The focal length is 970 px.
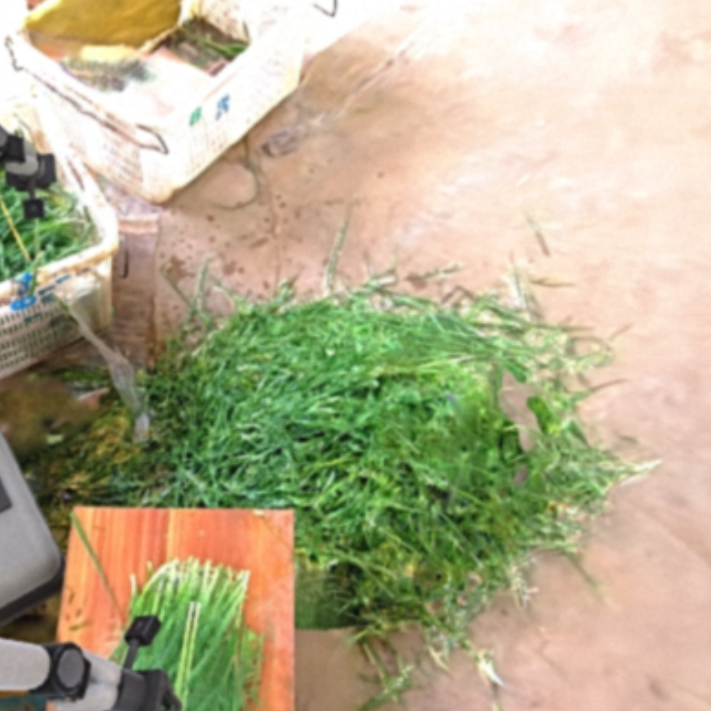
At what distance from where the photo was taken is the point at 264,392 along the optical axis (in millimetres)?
2058

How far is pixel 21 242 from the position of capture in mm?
2006

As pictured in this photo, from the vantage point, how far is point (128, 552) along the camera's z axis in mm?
1710

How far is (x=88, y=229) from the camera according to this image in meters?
2.091

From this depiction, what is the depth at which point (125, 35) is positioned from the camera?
248.5cm

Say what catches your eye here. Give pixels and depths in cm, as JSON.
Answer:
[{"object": "white crate", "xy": [159, 130], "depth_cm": 209.8}]

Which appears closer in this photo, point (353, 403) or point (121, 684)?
point (121, 684)

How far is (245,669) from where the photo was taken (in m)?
1.643

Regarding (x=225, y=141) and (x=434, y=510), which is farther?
(x=225, y=141)

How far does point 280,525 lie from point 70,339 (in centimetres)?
71.4

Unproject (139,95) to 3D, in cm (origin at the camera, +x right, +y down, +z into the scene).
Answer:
(-58.8, -70.6, 256.9)

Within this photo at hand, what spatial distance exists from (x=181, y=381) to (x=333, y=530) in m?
0.511

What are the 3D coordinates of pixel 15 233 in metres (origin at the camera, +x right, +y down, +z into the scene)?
(-0.717, -0.258, 2.015)

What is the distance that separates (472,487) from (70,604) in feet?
2.801

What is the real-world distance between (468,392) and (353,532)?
15.24 inches

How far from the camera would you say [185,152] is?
232.0 cm

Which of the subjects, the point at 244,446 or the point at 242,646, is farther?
the point at 244,446

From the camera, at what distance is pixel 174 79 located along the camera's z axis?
8.582 ft
